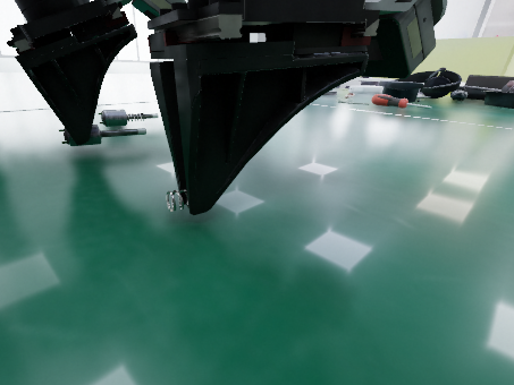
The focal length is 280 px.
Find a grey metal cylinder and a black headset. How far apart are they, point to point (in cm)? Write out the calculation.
Grey metal cylinder: at (120, 120), depth ≈ 41.1 cm
Black headset: at (404, 87), depth ≈ 82.7 cm
Gap across the image ≈ 71.9 cm
Depth gap = 82.7 - 41.1 = 41.6 cm
Distance = sqrt(gap across the image^2 + depth gap^2) = sqrt(71.9^2 + 41.6^2) = 83.1 cm
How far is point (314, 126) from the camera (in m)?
0.47
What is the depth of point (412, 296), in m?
0.12
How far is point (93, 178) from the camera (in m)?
0.23
